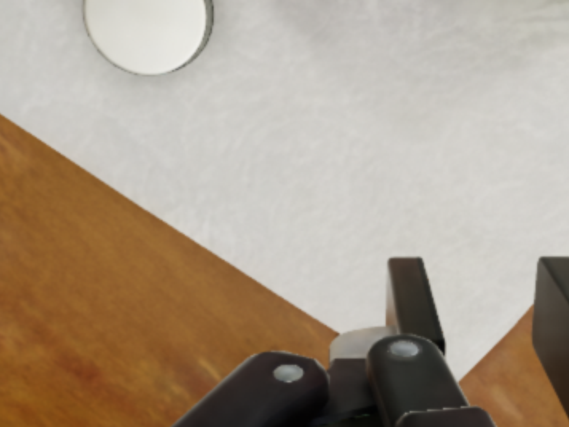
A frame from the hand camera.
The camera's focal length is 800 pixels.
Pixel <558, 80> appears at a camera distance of 0.282 metres.
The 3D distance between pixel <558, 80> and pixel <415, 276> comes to 0.158 metres.
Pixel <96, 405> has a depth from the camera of 0.336 metres.
